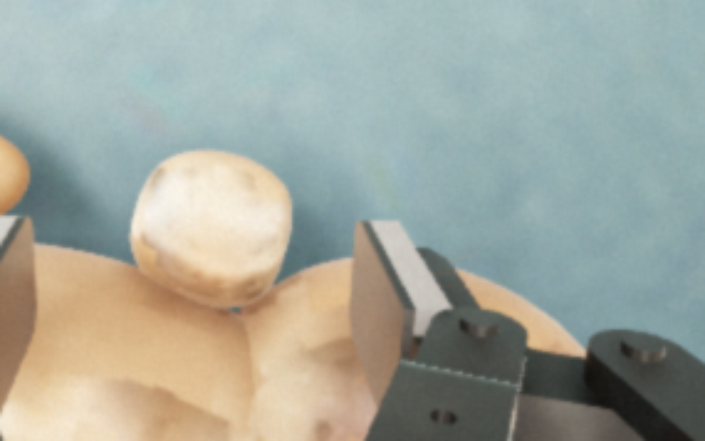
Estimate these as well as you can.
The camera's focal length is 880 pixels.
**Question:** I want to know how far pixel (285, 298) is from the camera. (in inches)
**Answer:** 7.3 inches.

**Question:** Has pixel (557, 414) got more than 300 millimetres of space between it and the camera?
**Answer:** No.

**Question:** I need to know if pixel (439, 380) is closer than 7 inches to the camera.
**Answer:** Yes.

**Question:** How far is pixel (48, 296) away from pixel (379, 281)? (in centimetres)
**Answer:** Straight line: 6.8 centimetres.

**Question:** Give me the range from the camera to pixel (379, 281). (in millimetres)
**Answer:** 135 millimetres from the camera.

